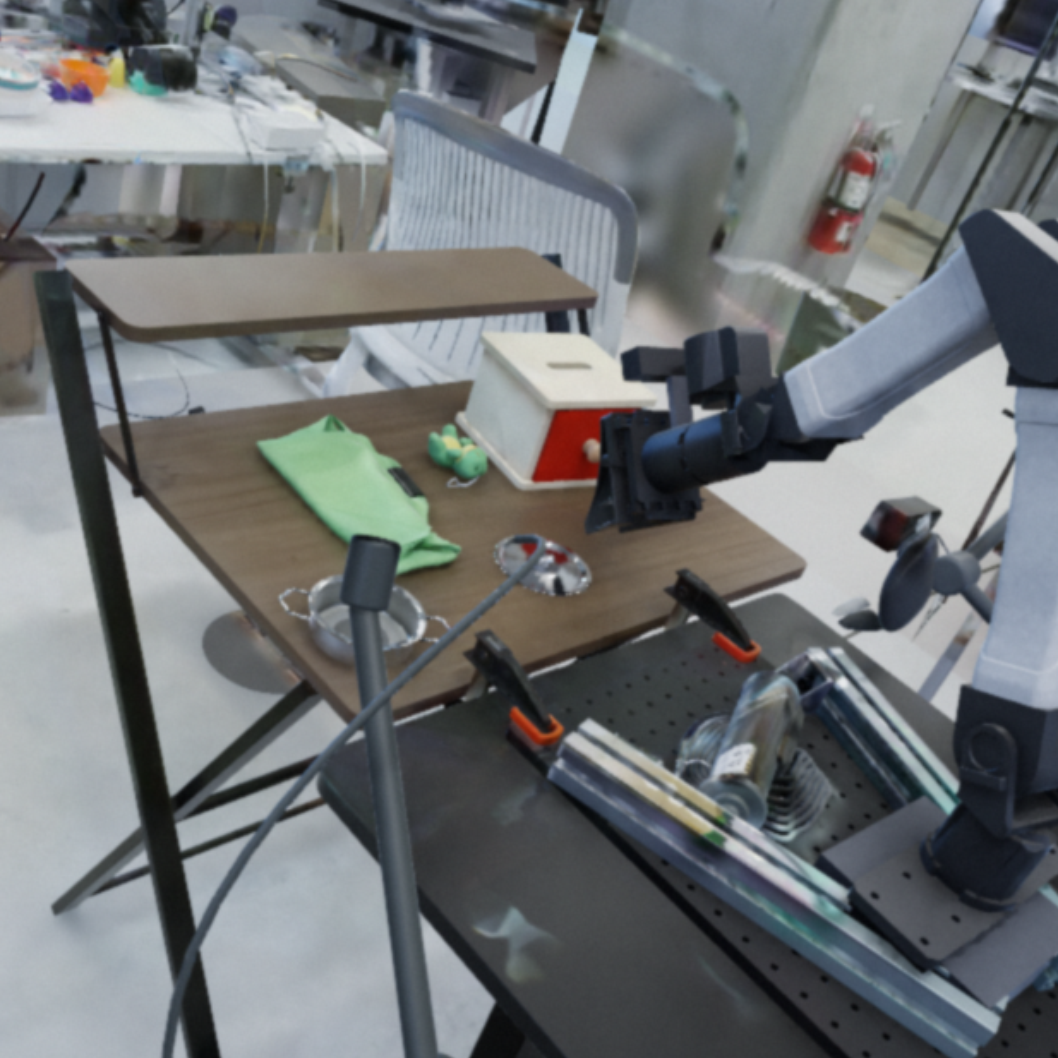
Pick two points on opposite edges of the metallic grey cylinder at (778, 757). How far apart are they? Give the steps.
Actual size: about 11.3 cm
Edges: (711, 713), (831, 793)
Size in pixels = sqrt((831 - 711)^2 + (793 - 713)^2) = 144 px
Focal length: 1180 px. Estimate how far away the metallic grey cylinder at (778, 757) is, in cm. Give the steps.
Depth = focal length * actual size / size in pixels = 1180 * 11.3 / 144 = 92.6 cm
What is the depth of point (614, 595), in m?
1.13
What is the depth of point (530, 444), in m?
1.23
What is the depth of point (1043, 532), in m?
0.72
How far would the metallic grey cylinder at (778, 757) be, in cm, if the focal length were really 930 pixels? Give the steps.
Depth = focal length * actual size / size in pixels = 930 * 11.3 / 144 = 73.0 cm
